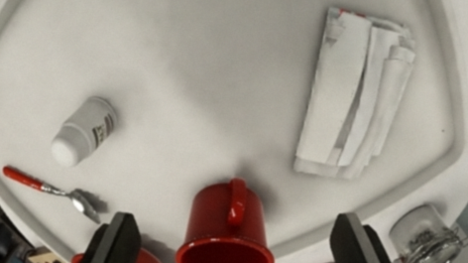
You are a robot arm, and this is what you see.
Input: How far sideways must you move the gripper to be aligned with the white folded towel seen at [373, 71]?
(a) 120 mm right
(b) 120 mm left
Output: (a)
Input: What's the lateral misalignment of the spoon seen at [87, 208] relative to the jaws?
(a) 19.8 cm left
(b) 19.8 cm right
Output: (a)
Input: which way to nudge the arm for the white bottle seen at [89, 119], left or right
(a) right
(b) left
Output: (b)
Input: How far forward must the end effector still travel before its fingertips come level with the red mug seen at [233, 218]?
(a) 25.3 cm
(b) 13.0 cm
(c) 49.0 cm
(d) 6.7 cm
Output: (d)
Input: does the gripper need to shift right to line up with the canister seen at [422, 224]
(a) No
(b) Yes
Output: (b)
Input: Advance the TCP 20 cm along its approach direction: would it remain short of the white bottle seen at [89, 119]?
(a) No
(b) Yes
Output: (a)
